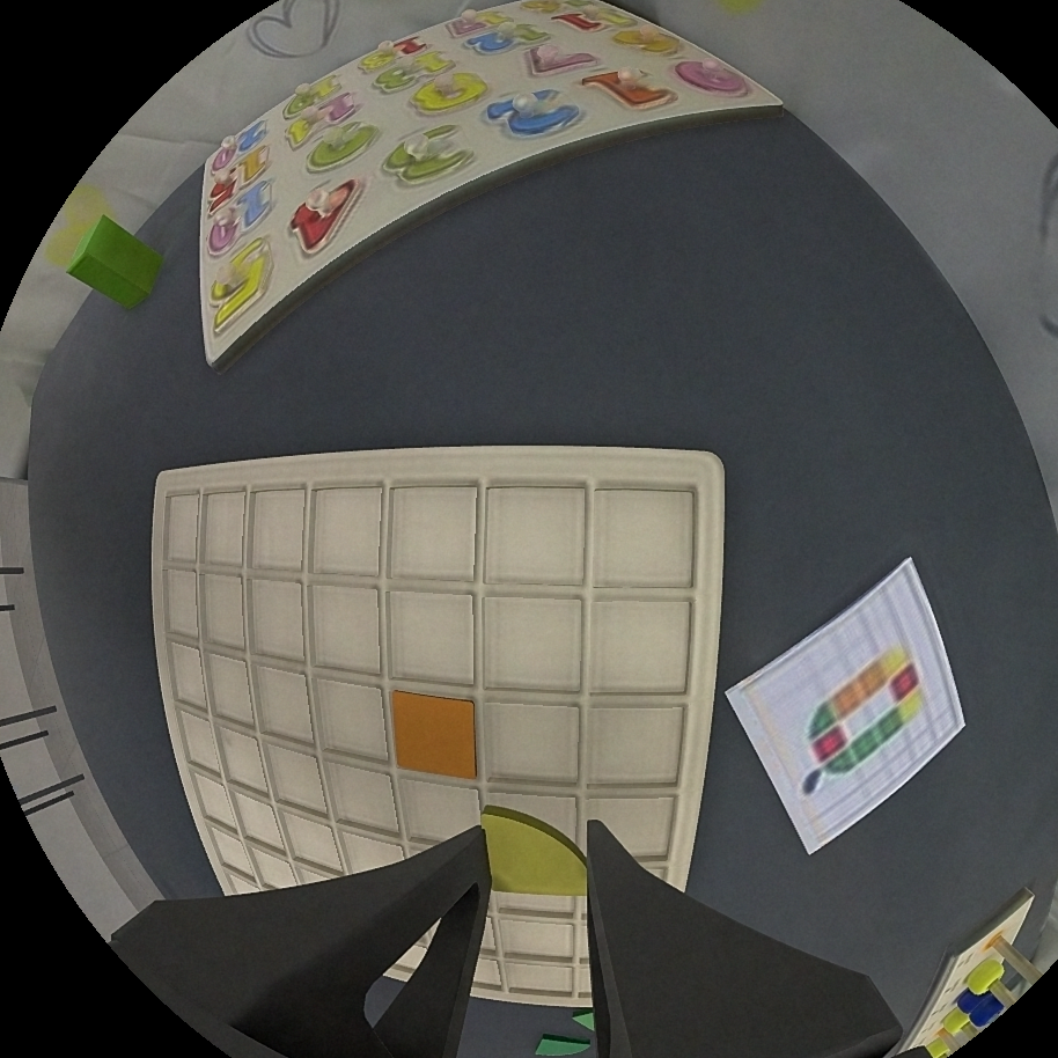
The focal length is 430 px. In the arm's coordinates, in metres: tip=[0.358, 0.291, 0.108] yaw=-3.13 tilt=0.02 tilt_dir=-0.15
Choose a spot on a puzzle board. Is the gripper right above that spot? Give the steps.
Puzzle board: at (506, 152)
Going straight down, the gripper lands at: (550, 790)
Gap right in the picture ~ -0.020 m
Gap up in the picture ~ 0.220 m
Picture right, in the arm's axes = (cos(yaw), sin(yaw)) = (cos(-3.13), sin(-3.13)) = (-1.000, -0.012)
Picture up, in the arm's axes = (-sin(yaw), cos(yaw)) = (0.012, -1.000)
Move = gap right * picture right + gap up * picture up = -0.020 * (-1.000, -0.012) + 0.220 * (0.012, -1.000) = (0.023, -0.220) m
Target = tip + move = (0.358, 0.291) + (0.023, -0.220) = (0.381, 0.071) m
Distance to move = sqrt(0.023**2 + (-0.220)**2) = 0.221 m
Lined up (within 0.02 m)? 0.221 >= 0.02, so no
